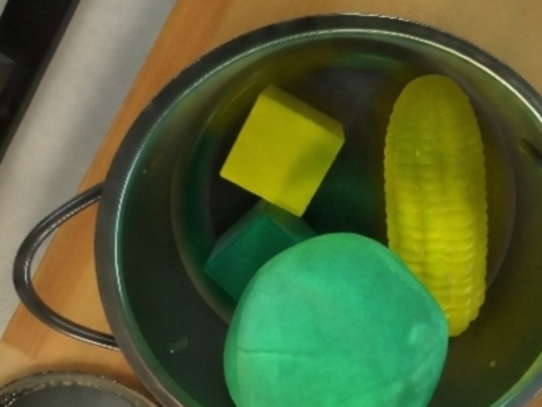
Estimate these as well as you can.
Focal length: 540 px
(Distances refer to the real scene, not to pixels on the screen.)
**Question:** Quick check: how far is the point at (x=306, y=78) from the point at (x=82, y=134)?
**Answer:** The direct distance between the point at (x=306, y=78) and the point at (x=82, y=134) works out to 683 millimetres.

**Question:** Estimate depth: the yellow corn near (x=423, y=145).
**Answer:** The yellow corn near (x=423, y=145) appears at a camera distance of 158 millimetres.

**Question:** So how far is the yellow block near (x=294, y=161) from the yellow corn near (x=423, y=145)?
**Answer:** The estimated distance from the yellow corn near (x=423, y=145) to the yellow block near (x=294, y=161) is 39 millimetres.

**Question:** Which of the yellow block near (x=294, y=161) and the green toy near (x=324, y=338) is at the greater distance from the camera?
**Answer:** When the yellow block near (x=294, y=161) and the green toy near (x=324, y=338) are compared by camera distance, the farther is the yellow block.

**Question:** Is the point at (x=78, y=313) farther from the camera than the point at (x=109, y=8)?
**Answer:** no

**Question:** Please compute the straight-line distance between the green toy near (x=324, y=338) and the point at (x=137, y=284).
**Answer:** A straight line from the green toy near (x=324, y=338) to the point at (x=137, y=284) would be 60 millimetres long.

